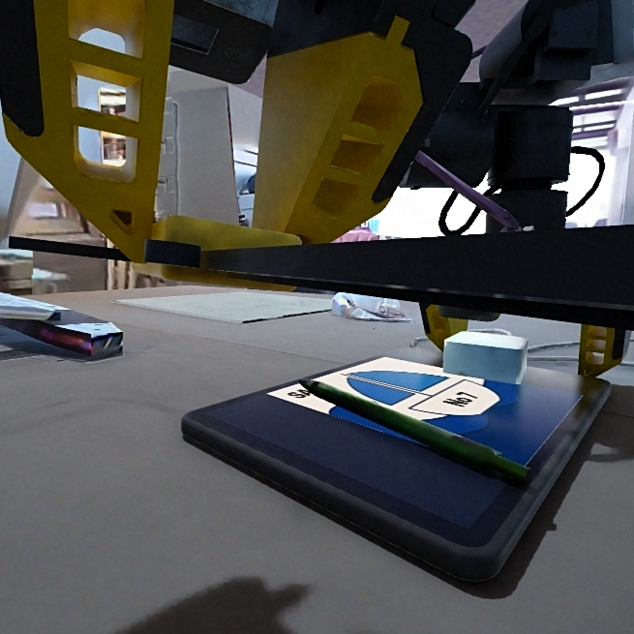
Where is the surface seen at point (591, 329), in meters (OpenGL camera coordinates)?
(0.200, -0.009, -0.313)

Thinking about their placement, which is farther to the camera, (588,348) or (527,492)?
(588,348)

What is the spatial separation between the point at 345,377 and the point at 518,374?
116 millimetres

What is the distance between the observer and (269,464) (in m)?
0.175

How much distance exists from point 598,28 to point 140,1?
1.135 feet

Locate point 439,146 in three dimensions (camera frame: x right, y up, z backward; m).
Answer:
(0.087, 0.121, -0.301)

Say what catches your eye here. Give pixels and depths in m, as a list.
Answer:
- white charger adapter (468, 346): 0.303 m
- green pen (418, 432): 0.192 m
- black tablet (301, 453): 0.182 m
- nail gun (81, 331): 0.382 m
- thin flat sheet (221, 307): 0.748 m

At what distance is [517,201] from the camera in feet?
1.038

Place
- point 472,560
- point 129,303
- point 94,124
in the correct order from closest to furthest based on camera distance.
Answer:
point 94,124 < point 472,560 < point 129,303

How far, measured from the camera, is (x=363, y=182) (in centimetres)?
10.3

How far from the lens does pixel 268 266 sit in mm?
53

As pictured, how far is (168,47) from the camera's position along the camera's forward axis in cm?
7.0

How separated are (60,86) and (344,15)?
0.057 metres

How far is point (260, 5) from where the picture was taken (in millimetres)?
140

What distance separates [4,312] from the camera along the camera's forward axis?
381mm

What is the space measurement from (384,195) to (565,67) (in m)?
0.269

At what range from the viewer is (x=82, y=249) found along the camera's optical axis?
12.4 cm

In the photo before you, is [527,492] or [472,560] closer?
[472,560]
